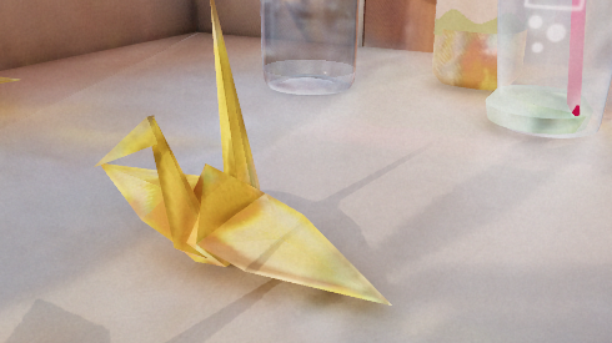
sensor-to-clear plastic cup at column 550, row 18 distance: 28.0 cm
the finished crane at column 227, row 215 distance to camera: 18.1 cm
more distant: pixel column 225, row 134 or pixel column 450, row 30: Pixel column 450, row 30
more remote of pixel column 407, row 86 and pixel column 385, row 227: Pixel column 407, row 86
